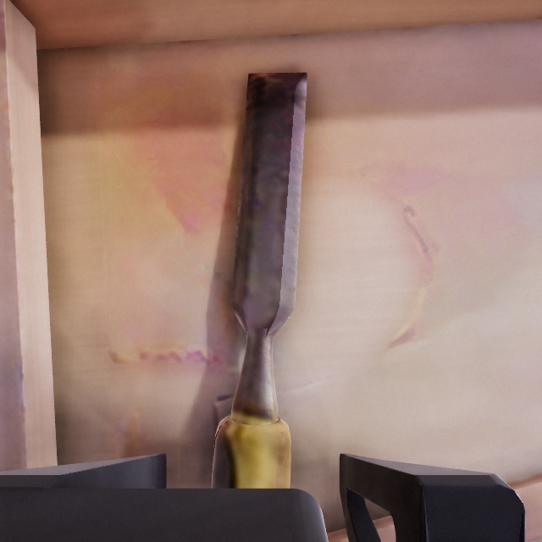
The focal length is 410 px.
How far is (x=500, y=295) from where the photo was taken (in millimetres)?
159

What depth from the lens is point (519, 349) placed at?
6.25 inches

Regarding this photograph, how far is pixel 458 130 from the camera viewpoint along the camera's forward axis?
0.16m

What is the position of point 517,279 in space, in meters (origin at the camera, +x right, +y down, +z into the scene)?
(0.096, 0.003, 0.160)

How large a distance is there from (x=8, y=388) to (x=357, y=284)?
0.12 metres

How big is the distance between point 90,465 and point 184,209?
0.09 metres

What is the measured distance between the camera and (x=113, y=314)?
0.521ft

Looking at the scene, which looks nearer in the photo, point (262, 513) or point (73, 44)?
point (262, 513)

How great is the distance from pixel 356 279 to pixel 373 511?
0.09 metres

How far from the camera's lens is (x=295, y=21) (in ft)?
0.50

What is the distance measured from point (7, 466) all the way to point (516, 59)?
9.08 inches

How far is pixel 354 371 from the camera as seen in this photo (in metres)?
0.16

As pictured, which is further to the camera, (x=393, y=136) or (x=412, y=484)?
(x=393, y=136)

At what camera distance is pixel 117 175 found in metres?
0.16

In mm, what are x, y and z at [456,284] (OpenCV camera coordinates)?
(72, 5, 159)

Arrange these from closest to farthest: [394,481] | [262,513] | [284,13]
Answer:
[262,513], [394,481], [284,13]

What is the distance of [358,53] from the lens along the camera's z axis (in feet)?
0.53
